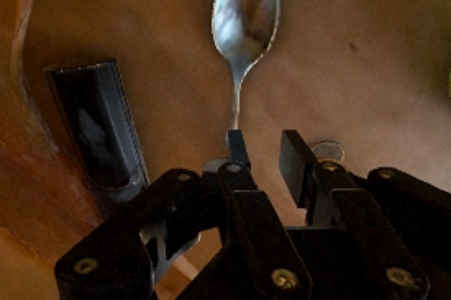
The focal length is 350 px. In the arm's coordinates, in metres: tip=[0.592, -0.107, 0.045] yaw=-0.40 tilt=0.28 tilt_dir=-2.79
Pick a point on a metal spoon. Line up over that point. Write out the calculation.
Metal spoon: at (243, 22)
Spot straight below the gripper: (265, 80)
Error right in the picture ≈ -0.017 m
Error up in the picture ≈ 0.038 m
Picture right, in the arm's axes = (cos(yaw), sin(yaw)) = (cos(-0.40), sin(-0.40)) = (0.921, -0.389)
Picture up, in the arm's axes = (-sin(yaw), cos(yaw)) = (0.389, 0.921)
Move = error right * picture right + error up * picture up = -0.017 * (0.921, -0.389) + 0.038 * (0.389, 0.921) = (-0.001, 0.042) m
New position = tip + move = (0.592, -0.107) + (-0.001, 0.042) = (0.591, -0.065) m
Length of the move = sqrt((-0.001)^2 + 0.042^2) = 0.042 m
Lined up before moving (within 0.02 m)? 0.042 >= 0.02, so no
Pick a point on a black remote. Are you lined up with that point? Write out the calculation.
Black remote: at (120, 176)
Spot straight below the gripper: (265, 80)
Error right in the picture ≈ -0.102 m
Error up in the picture ≈ -0.075 m
Picture right, in the arm's axes = (cos(yaw), sin(yaw)) = (cos(-0.40), sin(-0.40)) = (0.921, -0.389)
Picture up, in the arm's axes = (-sin(yaw), cos(yaw)) = (0.389, 0.921)
Move = error right * picture right + error up * picture up = -0.102 * (0.921, -0.389) + (-0.075) * (0.389, 0.921) = (-0.123, -0.029) m
New position = tip + move = (0.592, -0.107) + (-0.123, -0.029) = (0.469, -0.136) m
Length of the move = sqrt((-0.123)^2 + (-0.029)^2) = 0.126 m
Lined up (within 0.02 m)? 0.126 >= 0.02, so no
